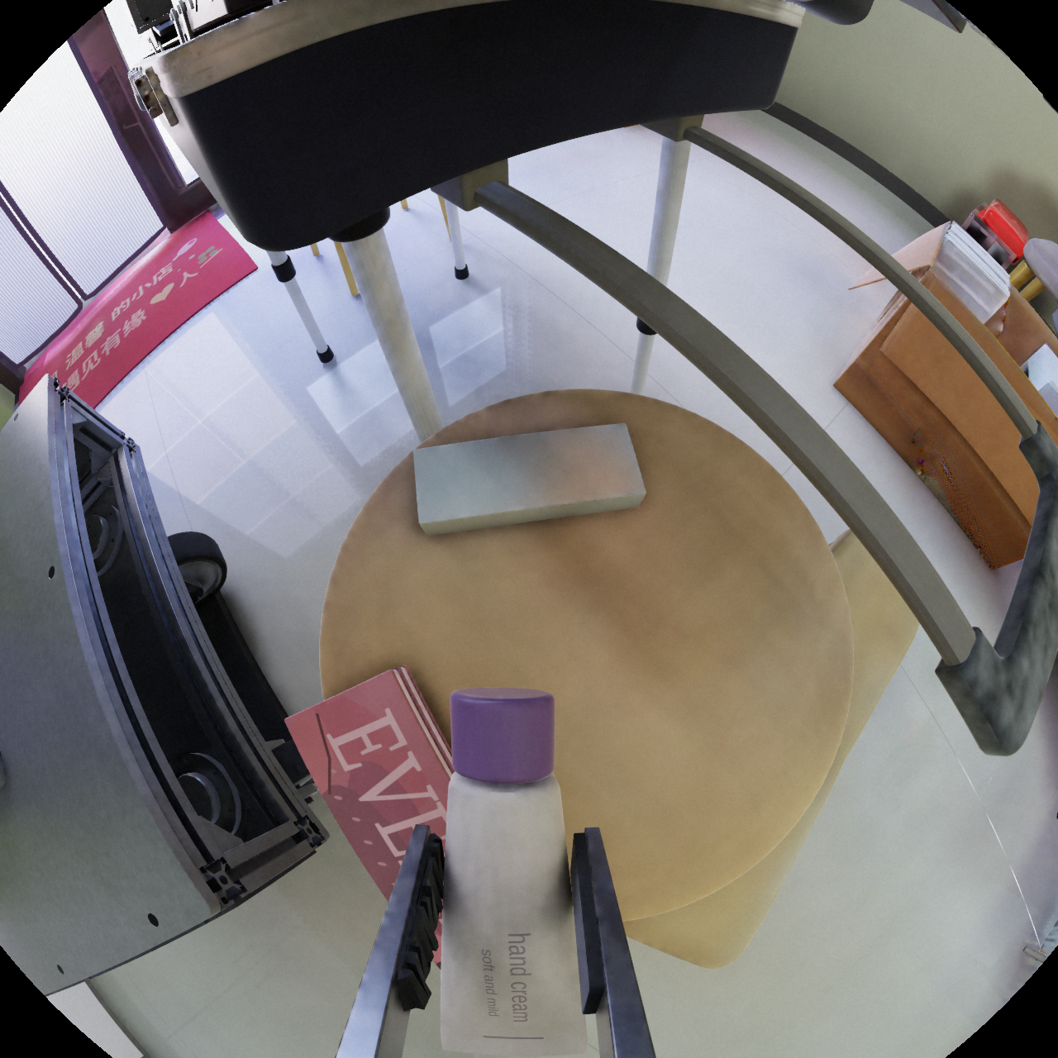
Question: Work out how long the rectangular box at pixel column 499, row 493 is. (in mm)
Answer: 114

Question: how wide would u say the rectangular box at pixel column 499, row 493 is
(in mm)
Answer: 46

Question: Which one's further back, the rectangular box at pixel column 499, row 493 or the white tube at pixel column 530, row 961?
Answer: rectangular box

